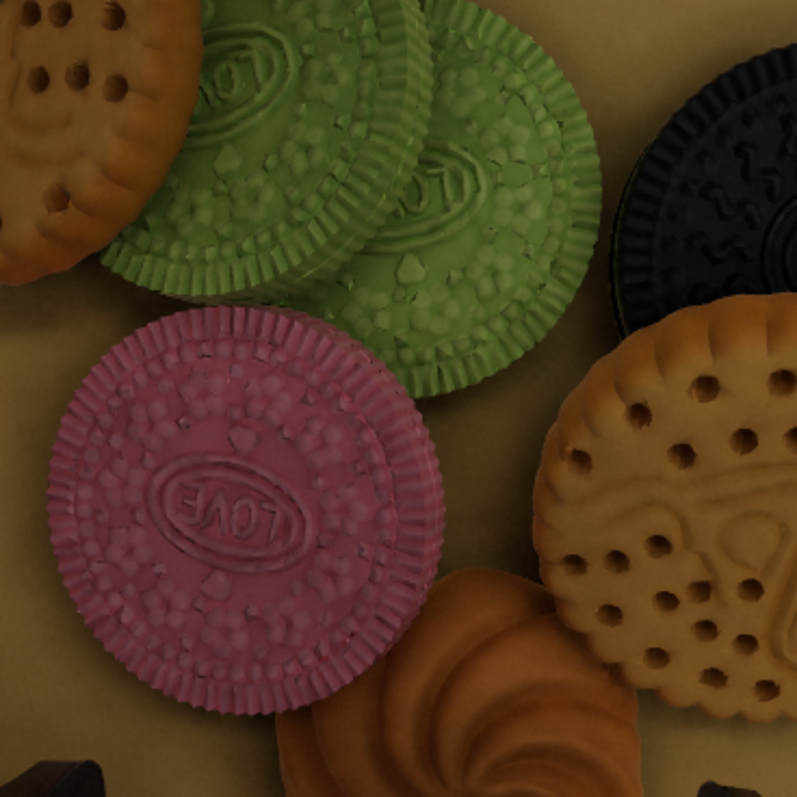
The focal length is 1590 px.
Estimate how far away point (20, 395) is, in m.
0.184
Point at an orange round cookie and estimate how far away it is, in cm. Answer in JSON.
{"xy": [793, 455], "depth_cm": 15.5}
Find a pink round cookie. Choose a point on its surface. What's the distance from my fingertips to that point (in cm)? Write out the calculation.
Where the fingertips would meet: pixel (397, 761), depth ≈ 14.3 cm
Pink round cookie: pixel (219, 557), depth ≈ 17.2 cm
Forward = object depth − fingertip depth = 17.2 − 14.3 = 2.9 cm
Right of the fingertips ≈ -2.0 cm
Down from the fingertips ≈ -1.7 cm
Distance = √(forward² + right² + down²) = √(2.9² + (-2.0)² + (-1.7)²) = 3.9 cm
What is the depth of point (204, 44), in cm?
16.8
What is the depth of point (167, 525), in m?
0.174
